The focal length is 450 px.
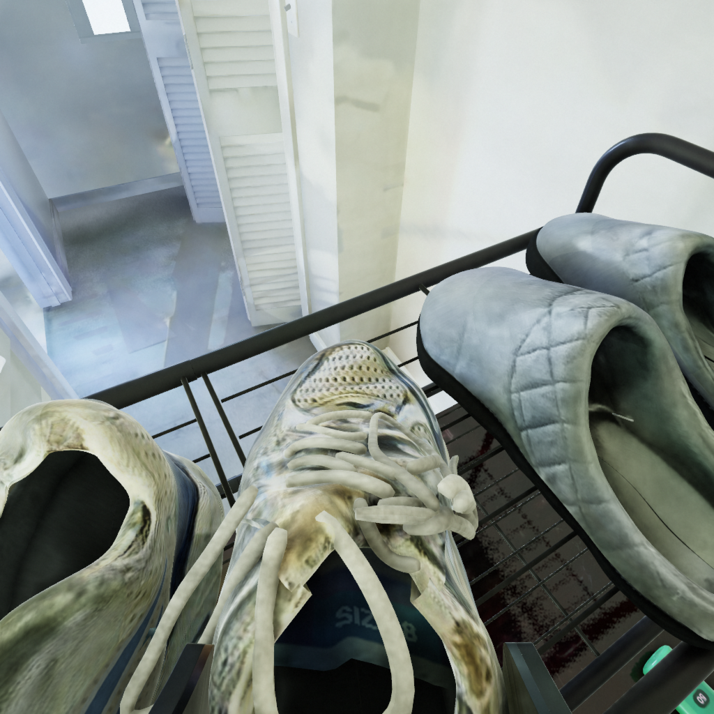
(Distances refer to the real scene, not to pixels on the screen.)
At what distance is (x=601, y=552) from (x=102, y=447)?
22.5cm

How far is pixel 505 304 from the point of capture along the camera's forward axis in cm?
27.0

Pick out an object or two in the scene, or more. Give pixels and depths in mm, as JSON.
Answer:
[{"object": "black metal rack", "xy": [350, 307], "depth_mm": 356}]

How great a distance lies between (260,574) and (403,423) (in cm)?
10.7

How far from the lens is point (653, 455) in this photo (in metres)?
0.245

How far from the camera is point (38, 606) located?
0.128 metres

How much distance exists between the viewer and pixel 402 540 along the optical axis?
0.117 metres

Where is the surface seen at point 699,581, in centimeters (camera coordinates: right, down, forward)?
(15.3, 10.1, 20.0)

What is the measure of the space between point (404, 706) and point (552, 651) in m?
0.489

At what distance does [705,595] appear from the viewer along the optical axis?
7.09 inches

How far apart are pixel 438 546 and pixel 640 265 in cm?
25.4

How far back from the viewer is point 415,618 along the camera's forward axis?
0.136 metres

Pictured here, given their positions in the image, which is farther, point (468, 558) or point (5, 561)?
point (468, 558)

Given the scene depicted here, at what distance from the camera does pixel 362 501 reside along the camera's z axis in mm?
120

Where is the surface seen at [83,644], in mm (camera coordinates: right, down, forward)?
(-83, 88, 137)

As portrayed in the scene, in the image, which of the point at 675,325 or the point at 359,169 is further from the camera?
the point at 359,169

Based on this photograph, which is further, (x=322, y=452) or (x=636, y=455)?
(x=636, y=455)

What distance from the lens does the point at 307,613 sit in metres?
0.134
